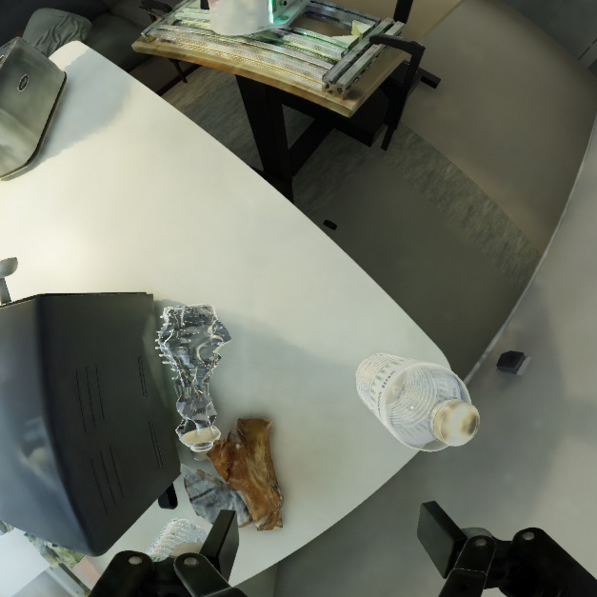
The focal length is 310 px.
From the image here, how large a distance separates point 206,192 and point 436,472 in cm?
96.7

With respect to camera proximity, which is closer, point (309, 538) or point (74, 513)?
point (74, 513)

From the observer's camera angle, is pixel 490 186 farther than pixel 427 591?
Yes

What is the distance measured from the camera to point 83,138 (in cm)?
39.4

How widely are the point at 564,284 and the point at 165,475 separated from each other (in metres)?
1.278

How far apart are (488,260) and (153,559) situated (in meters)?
1.364

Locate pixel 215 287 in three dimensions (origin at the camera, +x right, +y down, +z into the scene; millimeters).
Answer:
(-99, -14, 357)

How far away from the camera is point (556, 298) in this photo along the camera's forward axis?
2.716ft

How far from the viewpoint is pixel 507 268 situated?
1086 mm

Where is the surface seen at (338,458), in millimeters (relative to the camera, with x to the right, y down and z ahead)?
(48, 193, 332)

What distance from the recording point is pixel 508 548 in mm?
66

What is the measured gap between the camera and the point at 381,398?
0.209 meters

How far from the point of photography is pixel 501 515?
44.8cm

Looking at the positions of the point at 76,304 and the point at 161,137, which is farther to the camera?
the point at 161,137

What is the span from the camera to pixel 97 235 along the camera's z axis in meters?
0.371

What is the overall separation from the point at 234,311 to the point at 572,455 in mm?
725

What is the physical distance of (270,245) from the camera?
360 millimetres
